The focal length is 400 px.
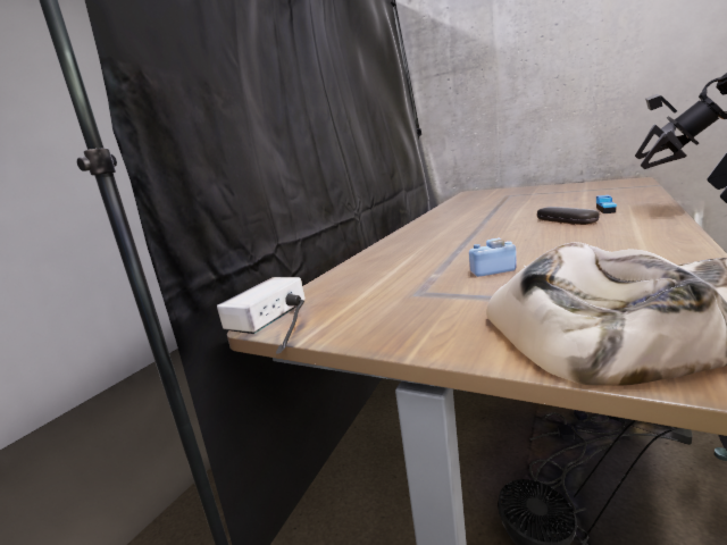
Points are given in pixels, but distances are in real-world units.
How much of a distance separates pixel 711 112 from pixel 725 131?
0.747 metres

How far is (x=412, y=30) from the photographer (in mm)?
1757

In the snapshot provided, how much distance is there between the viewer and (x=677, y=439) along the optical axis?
1.399 metres

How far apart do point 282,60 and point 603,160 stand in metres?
1.278

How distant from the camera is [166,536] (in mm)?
1326

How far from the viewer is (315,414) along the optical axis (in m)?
0.992

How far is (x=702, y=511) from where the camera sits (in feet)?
3.778

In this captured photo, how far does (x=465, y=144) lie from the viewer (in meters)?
1.802

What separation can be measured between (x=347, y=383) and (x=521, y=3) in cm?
155.1

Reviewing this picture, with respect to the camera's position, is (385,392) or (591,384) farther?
(385,392)

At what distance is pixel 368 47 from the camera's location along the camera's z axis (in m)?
1.451

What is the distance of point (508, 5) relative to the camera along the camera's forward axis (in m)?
1.559

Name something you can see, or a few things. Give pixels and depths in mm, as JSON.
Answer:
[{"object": "black glasses case", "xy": [582, 214], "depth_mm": 970}, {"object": "floor fan", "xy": [542, 521], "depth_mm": 1099}, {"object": "white power outlet box", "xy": [269, 295], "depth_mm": 661}]

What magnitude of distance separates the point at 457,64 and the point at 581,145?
0.618 m

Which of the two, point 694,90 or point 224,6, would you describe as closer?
point 224,6

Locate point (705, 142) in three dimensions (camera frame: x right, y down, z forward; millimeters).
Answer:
(1202, -457, 1404)

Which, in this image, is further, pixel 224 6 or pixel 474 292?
pixel 224 6

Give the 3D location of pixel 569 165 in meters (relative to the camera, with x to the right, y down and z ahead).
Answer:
(0.840, -0.437, 1.628)
